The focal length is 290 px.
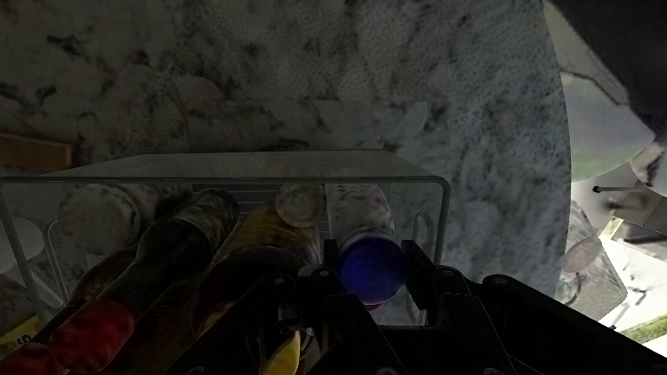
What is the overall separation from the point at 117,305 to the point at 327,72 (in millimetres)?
229

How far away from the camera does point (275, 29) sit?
25.6 cm

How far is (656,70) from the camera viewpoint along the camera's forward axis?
572mm

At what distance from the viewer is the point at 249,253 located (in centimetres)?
17.2

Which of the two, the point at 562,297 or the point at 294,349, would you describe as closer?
the point at 294,349

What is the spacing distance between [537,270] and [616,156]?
43.5cm

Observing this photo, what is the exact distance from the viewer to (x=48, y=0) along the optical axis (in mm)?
240

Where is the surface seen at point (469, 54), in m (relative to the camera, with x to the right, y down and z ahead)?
(0.117, -0.113, 0.272)

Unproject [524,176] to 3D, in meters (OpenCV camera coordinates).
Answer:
(0.186, -0.009, 0.302)

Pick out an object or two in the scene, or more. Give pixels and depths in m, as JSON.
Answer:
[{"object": "bottle", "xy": [171, 265], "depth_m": 0.168}]

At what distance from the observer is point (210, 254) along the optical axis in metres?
0.199

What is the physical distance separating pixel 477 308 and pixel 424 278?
0.039 m

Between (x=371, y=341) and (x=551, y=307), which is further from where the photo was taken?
(x=551, y=307)

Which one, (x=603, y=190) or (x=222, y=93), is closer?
(x=222, y=93)

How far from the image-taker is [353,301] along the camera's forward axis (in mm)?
93

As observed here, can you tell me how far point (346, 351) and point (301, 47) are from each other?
0.815ft

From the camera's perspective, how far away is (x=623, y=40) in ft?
1.873

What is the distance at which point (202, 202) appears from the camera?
232 mm
